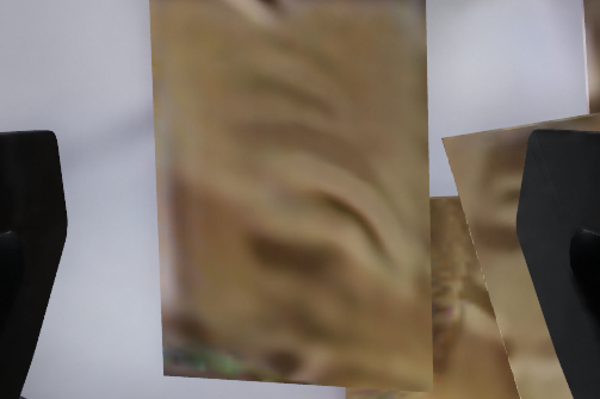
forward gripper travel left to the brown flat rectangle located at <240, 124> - 18 millimetres
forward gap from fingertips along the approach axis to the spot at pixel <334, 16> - 16 millimetres
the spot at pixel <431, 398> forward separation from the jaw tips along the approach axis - 18 millimetres
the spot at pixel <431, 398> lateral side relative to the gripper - right
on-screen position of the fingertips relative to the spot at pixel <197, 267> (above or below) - above
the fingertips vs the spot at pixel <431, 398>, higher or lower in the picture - higher
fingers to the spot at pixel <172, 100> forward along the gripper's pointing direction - 19 millimetres
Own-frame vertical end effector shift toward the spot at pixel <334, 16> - up
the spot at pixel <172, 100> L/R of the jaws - left
